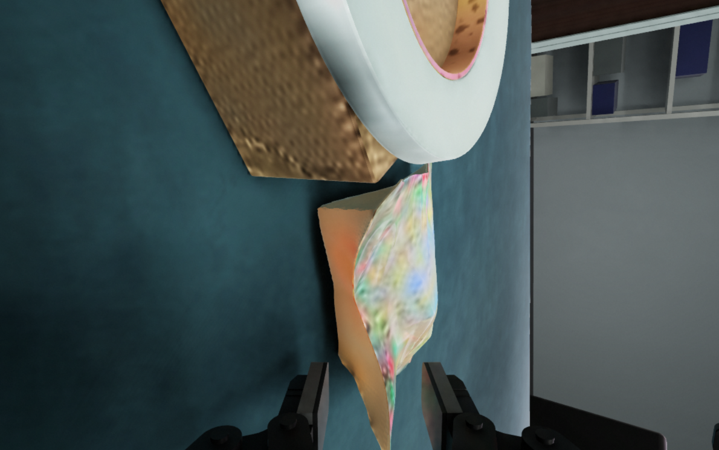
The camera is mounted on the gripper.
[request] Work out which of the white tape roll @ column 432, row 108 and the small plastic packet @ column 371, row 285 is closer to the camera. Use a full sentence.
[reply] In this photo, of the white tape roll @ column 432, row 108 and the small plastic packet @ column 371, row 285, the one closer to the camera is the white tape roll.
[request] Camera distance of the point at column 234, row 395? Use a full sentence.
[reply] The camera sees the point at column 234, row 395 at a depth of 15.2 centimetres.
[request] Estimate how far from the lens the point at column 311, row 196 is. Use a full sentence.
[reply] In this image, the depth of the point at column 311, row 196 is roughly 17.9 centimetres.
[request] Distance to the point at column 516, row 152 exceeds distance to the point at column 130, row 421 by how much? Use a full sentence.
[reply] The difference in camera distance, the point at column 516, row 152 minus the point at column 130, row 421, is 33.4 centimetres.
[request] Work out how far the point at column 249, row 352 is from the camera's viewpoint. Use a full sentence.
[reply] The point at column 249, row 352 lies at roughly 15.6 centimetres from the camera.
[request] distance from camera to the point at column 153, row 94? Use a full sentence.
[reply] The point at column 153, row 94 has a depth from the camera of 11.9 centimetres.
